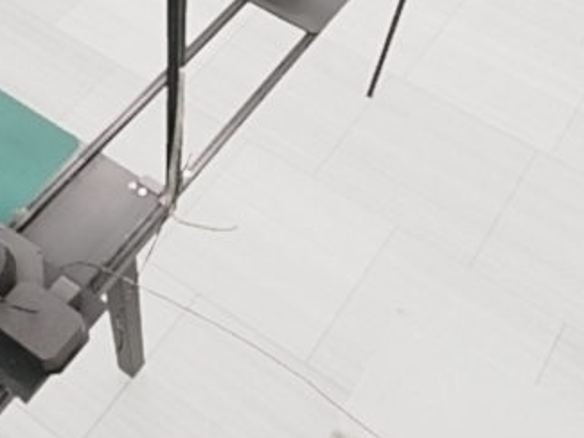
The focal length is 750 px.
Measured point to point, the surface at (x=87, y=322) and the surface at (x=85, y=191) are 0.26 metres apart.
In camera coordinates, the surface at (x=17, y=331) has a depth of 1.01 metres.
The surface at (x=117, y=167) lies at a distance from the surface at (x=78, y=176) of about 0.07 metres.
